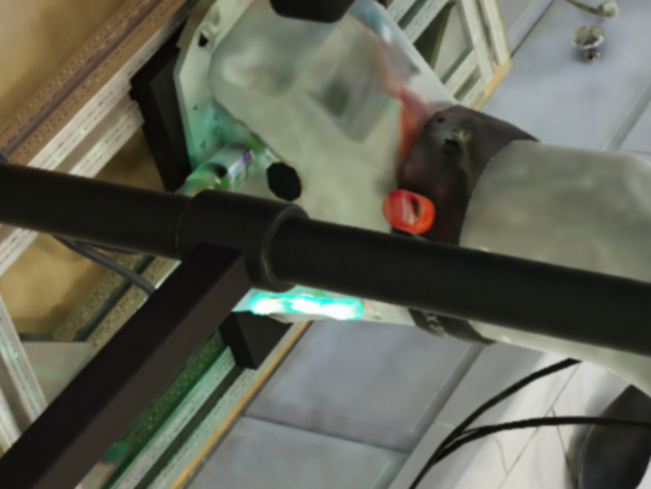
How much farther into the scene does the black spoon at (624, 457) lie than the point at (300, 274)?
It's 0.80 m deeper.

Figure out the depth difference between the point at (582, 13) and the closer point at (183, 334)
Around 1.06 m deeper.

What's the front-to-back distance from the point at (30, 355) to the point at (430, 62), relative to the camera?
Approximately 0.29 m.

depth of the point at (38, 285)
It's 1.23 m away.

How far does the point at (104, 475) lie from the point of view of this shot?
The depth is 1.25 m.

